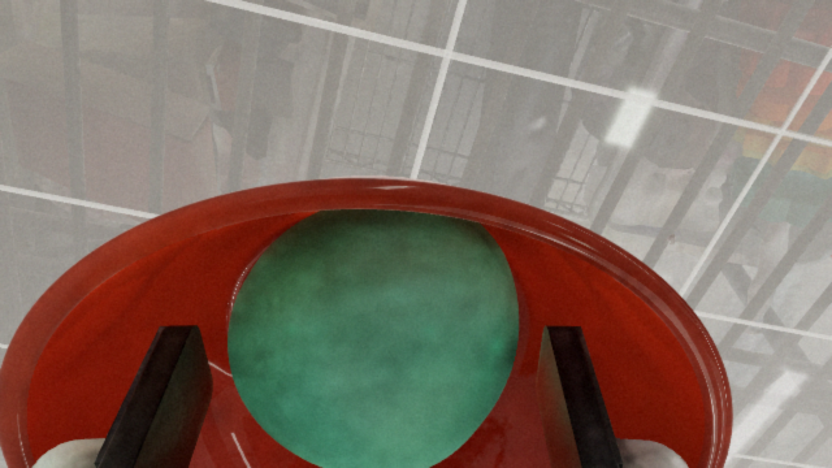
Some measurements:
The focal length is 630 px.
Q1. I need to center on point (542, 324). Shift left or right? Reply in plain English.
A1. Should be right.

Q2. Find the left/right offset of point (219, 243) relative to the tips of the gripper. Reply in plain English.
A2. I'd say 1.5 in left.

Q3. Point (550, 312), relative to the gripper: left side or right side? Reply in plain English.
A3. Hmm, right.

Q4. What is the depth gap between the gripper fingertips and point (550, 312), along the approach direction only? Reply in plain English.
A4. Estimated 0.9 in.

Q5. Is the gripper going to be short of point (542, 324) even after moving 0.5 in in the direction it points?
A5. Yes.

